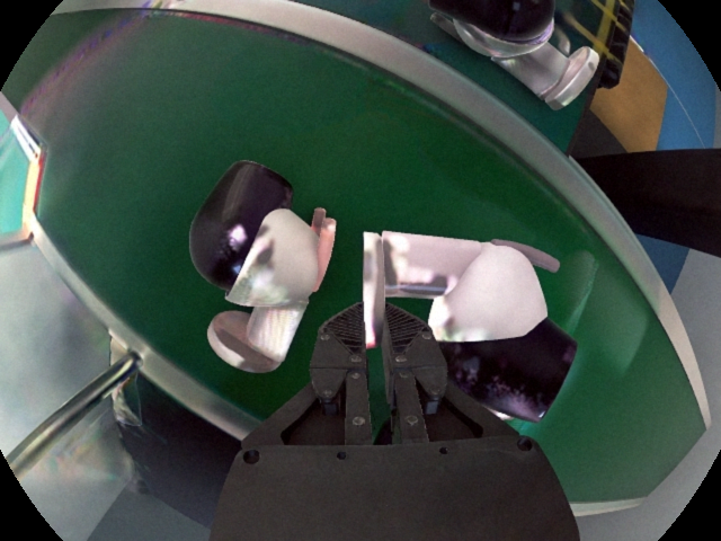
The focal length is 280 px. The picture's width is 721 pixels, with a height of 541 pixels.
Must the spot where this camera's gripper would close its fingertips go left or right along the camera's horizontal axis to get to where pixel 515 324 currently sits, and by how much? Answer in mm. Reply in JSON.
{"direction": "right", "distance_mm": 80}

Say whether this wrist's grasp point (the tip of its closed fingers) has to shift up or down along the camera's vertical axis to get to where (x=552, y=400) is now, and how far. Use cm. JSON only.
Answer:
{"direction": "down", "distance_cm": 4.4}

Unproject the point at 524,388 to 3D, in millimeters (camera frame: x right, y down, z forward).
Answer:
(95, 68, 131)

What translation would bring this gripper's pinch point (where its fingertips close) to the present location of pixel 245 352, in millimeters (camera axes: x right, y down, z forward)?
(-107, 38, 36)

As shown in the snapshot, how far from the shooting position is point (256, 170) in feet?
0.625

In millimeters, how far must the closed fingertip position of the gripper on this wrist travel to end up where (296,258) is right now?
68

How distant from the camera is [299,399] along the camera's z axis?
0.097m

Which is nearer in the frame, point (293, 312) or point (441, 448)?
point (441, 448)

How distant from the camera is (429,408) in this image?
94 millimetres

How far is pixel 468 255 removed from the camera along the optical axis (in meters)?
0.165

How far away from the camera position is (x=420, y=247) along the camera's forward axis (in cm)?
16.6

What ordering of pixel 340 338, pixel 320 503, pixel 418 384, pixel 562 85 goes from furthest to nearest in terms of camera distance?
pixel 562 85, pixel 340 338, pixel 418 384, pixel 320 503

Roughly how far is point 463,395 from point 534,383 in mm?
69

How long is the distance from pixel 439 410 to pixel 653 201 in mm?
607

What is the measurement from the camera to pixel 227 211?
17.0cm

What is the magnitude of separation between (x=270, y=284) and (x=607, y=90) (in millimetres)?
1585

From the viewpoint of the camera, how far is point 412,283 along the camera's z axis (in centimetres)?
16.8

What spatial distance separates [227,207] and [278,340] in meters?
0.118

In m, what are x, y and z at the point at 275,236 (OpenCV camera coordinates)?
(-0.058, -0.023, 0.181)

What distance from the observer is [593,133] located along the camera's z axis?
22.99 inches

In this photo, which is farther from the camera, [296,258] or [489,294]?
[296,258]

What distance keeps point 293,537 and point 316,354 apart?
8.7 centimetres

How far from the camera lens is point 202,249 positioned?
169 millimetres

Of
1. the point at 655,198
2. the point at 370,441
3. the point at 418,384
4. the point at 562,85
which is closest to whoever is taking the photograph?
the point at 370,441

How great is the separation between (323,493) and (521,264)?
0.164 m

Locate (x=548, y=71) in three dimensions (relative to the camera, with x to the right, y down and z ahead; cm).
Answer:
(16.5, -17.5, 16.0)

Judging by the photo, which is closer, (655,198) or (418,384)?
(418,384)
